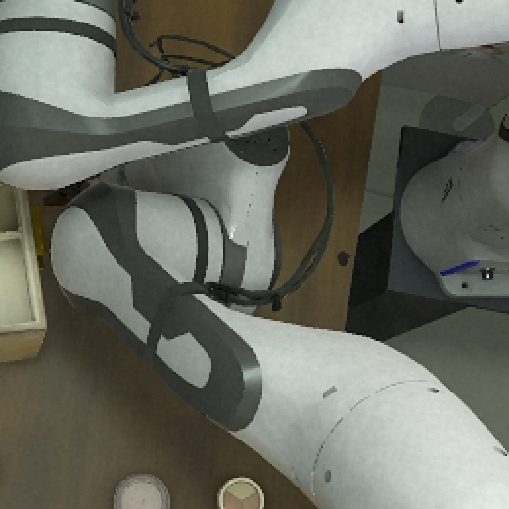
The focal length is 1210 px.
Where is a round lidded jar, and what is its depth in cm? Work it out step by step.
Location: (132, 498)
Edge pixels: (114, 502), (169, 502)
Size in the image = 169 − 114 = 55 px
Actual size ≈ 6.0 cm
Distance = focal length × actual size ÷ size in the image = 1210 × 6.0 ÷ 55 = 132.0 cm
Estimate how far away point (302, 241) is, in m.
1.40
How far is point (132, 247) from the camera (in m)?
0.86
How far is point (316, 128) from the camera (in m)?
1.43
